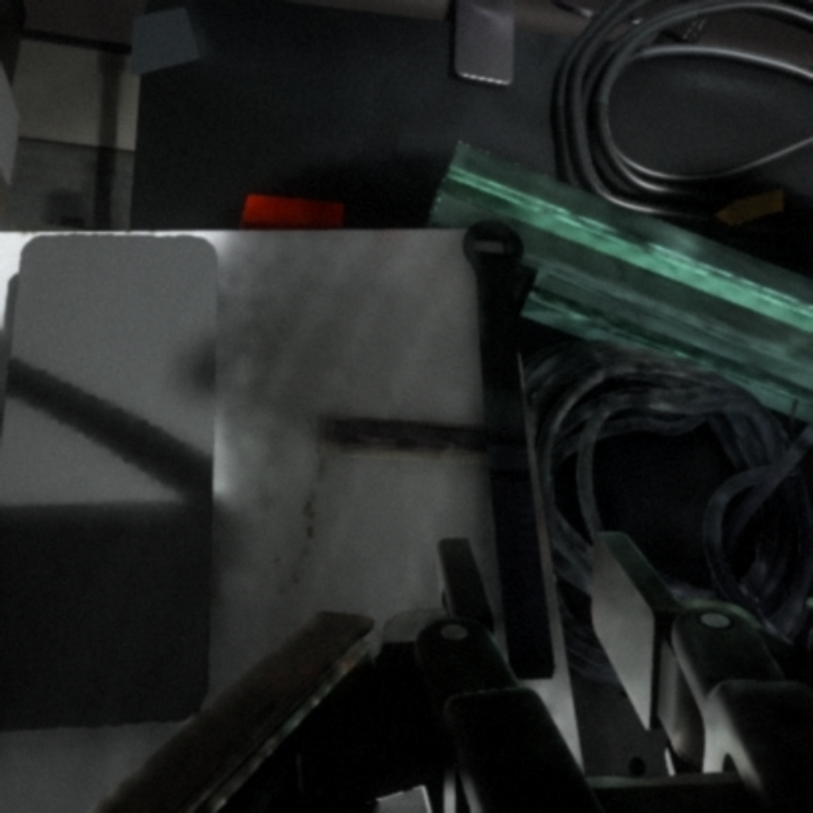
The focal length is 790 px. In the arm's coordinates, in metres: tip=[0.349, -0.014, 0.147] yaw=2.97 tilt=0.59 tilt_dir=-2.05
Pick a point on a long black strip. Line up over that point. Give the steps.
Long black strip: pixel (512, 453)
Where the gripper would land: (450, 604)
Offset right in the image ≈ 0.020 m
Offset up in the image ≈ 0.043 m
Image right, in the arm's axes = (cos(yaw), sin(yaw)) = (cos(2.97), sin(2.97)) = (-0.985, 0.171)
Image up, in the arm's axes = (-sin(yaw), cos(yaw)) = (-0.171, -0.985)
Move = offset right × image right + offset up × image up = 0.020 × (-0.985, 0.171) + 0.043 × (-0.171, -0.985) = (-0.027, -0.039) m
New position = tip + move = (0.349, -0.014) + (-0.027, -0.039) = (0.322, -0.053) m
Length of the move = √((-0.027)² + (-0.039)²) = 0.047 m
Lined up already (within 0.02 m)? 0.047 ≥ 0.02, so no
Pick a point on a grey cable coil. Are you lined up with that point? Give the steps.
Grey cable coil: pixel (793, 559)
Where the gripper would land: (450, 604)
Offset right in the image ≈ 0.143 m
Offset up in the image ≈ 0.017 m
Image right, in the arm's axes = (cos(yaw), sin(yaw)) = (cos(2.97), sin(2.97)) = (-0.985, 0.171)
Image up, in the arm's axes = (-sin(yaw), cos(yaw)) = (-0.171, -0.985)
Move = offset right × image right + offset up × image up = 0.143 × (-0.985, 0.171) + 0.017 × (-0.171, -0.985) = (-0.144, 0.008) m
New position = tip + move = (0.349, -0.014) + (-0.144, 0.008) = (0.205, -0.006) m
Length of the move = √((-0.144)² + 0.008²) = 0.144 m
Lined up (within 0.02 m)? 0.144 ≥ 0.02, so no
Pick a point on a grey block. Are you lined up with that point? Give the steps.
Grey block: pixel (75, 580)
Where the gripper would land: (450, 604)
Offset right in the image ≈ -0.098 m
Offset up in the image ≈ 0.005 m
Image right, in the arm's axes = (cos(yaw), sin(yaw)) = (cos(2.97), sin(2.97)) = (-0.985, 0.171)
Image up, in the arm's axes = (-sin(yaw), cos(yaw)) = (-0.171, -0.985)
Move = offset right × image right + offset up × image up = -0.098 × (-0.985, 0.171) + 0.005 × (-0.171, -0.985) = (0.096, -0.022) m
New position = tip + move = (0.349, -0.014) + (0.096, -0.022) = (0.445, -0.036) m
Length of the move = √(0.096² + (-0.022)²) = 0.098 m
Lined up (within 0.02 m)? 0.098 ≥ 0.02, so no
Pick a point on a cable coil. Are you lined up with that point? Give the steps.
Cable coil: pixel (604, 23)
Where the gripper would land: (450, 604)
Offset right in the image ≈ 0.105 m
Offset up in the image ≈ 0.276 m
Image right, in the arm's axes = (cos(yaw), sin(yaw)) = (cos(2.97), sin(2.97)) = (-0.985, 0.171)
Image up, in the arm's axes = (-sin(yaw), cos(yaw)) = (-0.171, -0.985)
Move = offset right × image right + offset up × image up = 0.105 × (-0.985, 0.171) + 0.276 × (-0.171, -0.985) = (-0.151, -0.254) m
New position = tip + move = (0.349, -0.014) + (-0.151, -0.254) = (0.198, -0.268) m
Length of the move = √((-0.151)² + (-0.254)²) = 0.295 m
Lined up (within 0.02 m)? 0.295 ≥ 0.02, so no
